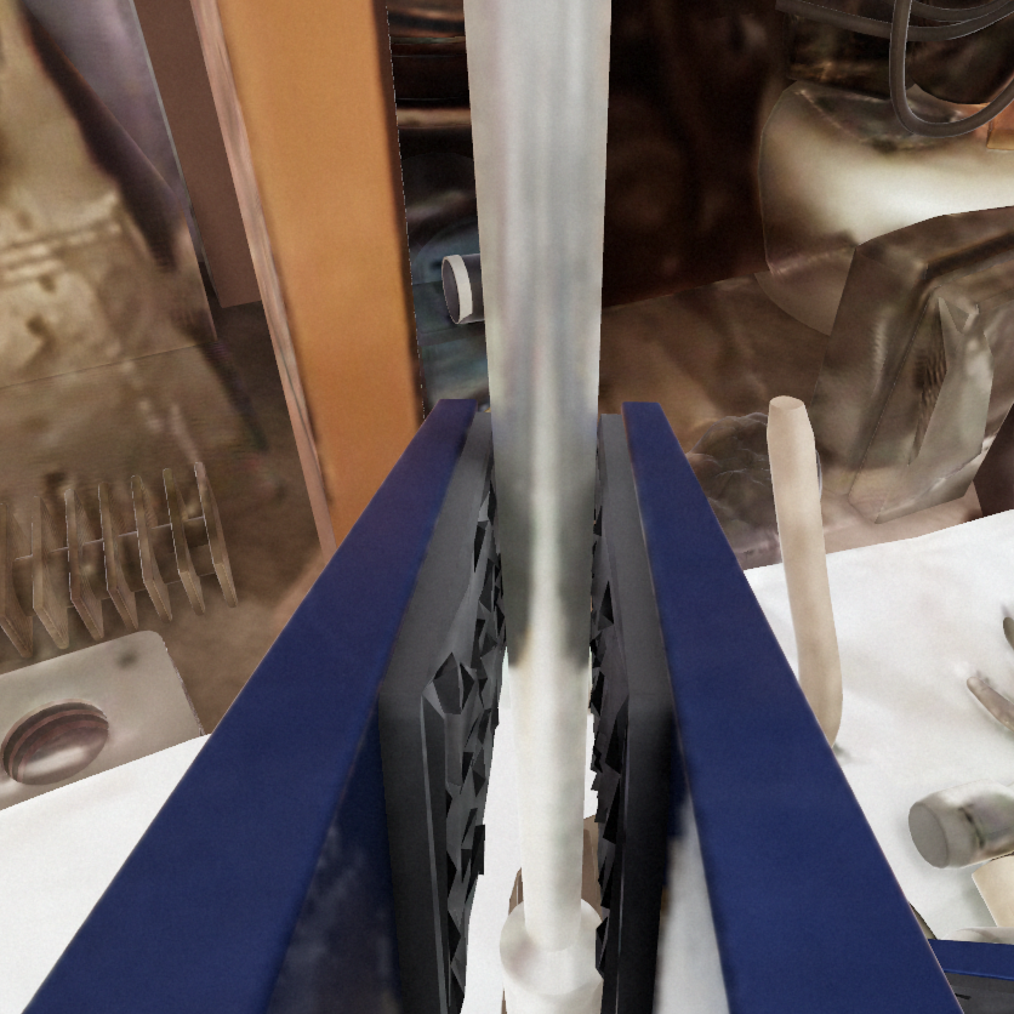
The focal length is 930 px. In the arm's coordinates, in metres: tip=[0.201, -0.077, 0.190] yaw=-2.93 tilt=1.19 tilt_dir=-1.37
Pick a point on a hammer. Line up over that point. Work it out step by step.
Hammer: at (967, 821)
Where the gripper would land: (544, 1005)
Error right in the image ≈ 0.161 m
Error up in the image ≈ 0.102 m
Image right, in the arm's axes = (cos(yaw), sin(yaw)) = (cos(-2.93), sin(-2.93)) = (-0.978, -0.210)
Image up, in the arm's axes = (-sin(yaw), cos(yaw)) = (0.210, -0.978)
Move = error right × image right + error up × image up = 0.161 × (-0.978, -0.210) + 0.102 × (0.210, -0.978) = (-0.136, -0.134) m
New position = tip + move = (0.201, -0.077) + (-0.136, -0.134) = (0.065, -0.211) m
Distance to move = √((-0.136)² + (-0.134)²) = 0.191 m
Lined up to begin with (within 0.02 m)? 0.191 ≥ 0.02, so no
